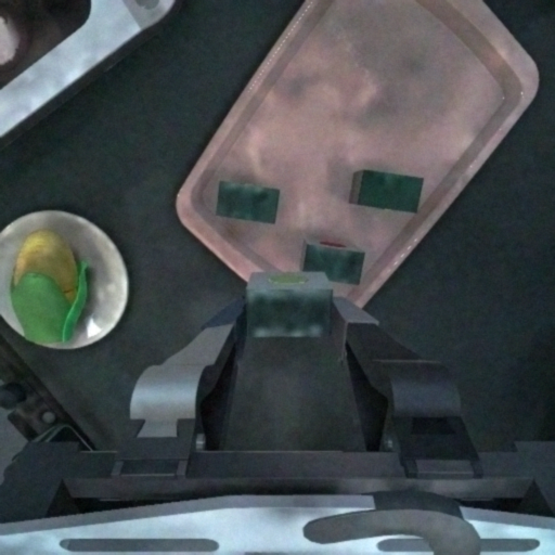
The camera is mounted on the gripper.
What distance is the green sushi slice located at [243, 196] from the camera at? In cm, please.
24.3 cm
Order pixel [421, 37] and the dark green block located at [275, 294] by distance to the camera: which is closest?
the dark green block located at [275, 294]
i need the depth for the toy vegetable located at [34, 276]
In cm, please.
24.4 cm
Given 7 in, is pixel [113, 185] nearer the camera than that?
no
